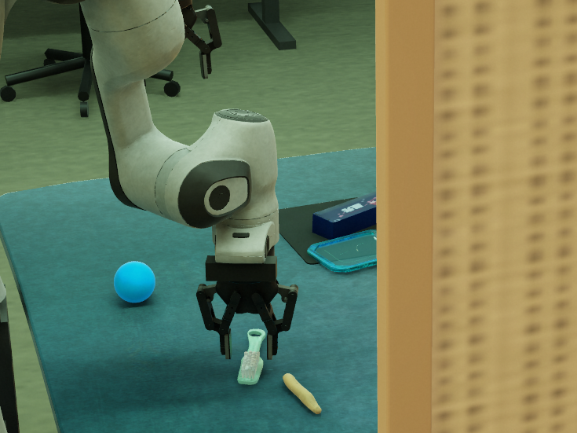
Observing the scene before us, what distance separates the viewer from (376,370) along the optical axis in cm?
219.1

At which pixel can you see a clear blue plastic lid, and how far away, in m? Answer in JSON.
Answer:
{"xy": [350, 260], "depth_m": 2.532}

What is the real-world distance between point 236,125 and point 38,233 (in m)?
0.766

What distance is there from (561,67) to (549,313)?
6.18 inches

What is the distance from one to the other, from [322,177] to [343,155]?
0.391 ft

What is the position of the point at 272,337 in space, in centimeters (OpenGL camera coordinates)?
(-2.2, -16.3, -216.4)

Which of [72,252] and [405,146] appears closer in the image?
[405,146]

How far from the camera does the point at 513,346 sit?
987 millimetres

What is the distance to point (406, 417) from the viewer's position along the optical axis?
96.6cm

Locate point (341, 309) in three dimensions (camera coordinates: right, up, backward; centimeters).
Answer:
(7.9, -13.7, -237.7)

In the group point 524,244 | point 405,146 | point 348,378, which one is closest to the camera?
point 405,146

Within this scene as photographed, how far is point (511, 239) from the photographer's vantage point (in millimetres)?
959

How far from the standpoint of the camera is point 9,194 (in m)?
2.860

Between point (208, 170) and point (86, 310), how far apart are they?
1.647 feet

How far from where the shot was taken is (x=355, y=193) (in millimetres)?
2820

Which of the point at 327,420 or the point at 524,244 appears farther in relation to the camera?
the point at 327,420

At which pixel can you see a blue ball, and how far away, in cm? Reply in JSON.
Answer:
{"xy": [133, 273], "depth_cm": 238.5}

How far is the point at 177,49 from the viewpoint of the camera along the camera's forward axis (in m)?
1.894

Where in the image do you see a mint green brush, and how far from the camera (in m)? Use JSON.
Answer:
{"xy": [250, 361], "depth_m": 2.185}

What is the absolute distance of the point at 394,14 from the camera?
2.861 ft
